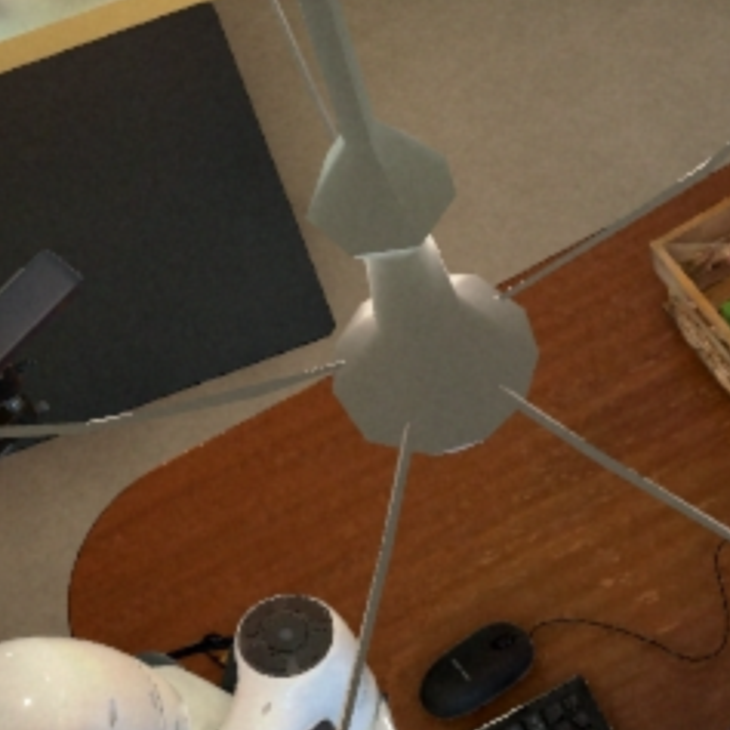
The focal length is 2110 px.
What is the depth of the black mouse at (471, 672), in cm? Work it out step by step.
Actual size ≈ 11.3 cm
Edges: (422, 706), (529, 634)
Size in the image = sqrt((529 - 422)^2 + (706 - 634)^2) = 129 px
Depth = focal length * actual size / size in the image = 2110 * 11.3 / 129 = 184.8 cm
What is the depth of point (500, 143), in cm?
314.8
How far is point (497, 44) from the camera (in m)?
3.25
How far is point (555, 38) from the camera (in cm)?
324.5
